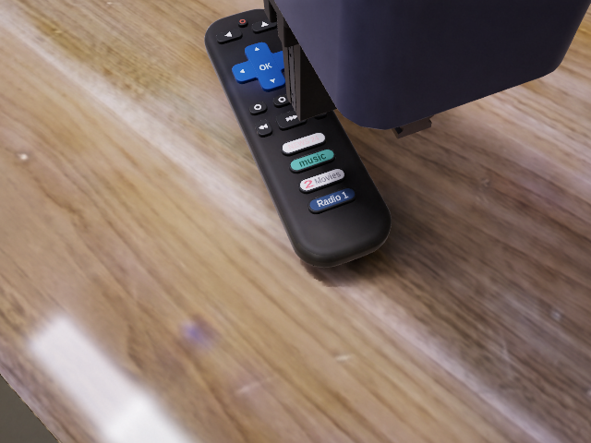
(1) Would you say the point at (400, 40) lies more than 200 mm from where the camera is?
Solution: No
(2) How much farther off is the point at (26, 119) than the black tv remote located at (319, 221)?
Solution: About 57 mm
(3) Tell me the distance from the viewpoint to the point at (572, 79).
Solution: About 283 mm
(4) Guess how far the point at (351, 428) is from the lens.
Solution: About 204 mm
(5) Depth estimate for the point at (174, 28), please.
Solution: About 309 mm
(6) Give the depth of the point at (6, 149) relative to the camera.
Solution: About 272 mm
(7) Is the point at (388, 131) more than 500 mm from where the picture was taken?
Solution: No
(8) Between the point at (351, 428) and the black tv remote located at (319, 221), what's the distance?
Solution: About 75 mm
